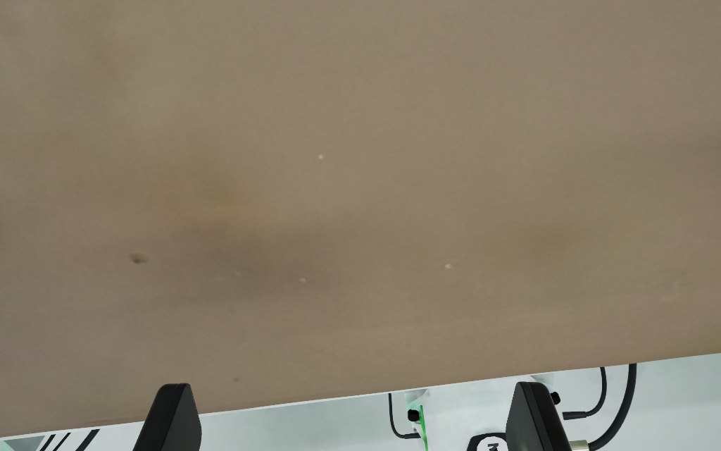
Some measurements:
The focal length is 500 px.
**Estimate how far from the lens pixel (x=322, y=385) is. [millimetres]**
About 475 mm.

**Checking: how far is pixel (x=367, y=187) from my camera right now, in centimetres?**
About 35.6 cm.

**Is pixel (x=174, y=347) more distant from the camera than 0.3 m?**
Yep.

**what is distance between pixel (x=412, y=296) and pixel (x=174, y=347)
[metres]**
About 0.221 m.

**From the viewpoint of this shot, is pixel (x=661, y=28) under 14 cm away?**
Nope.

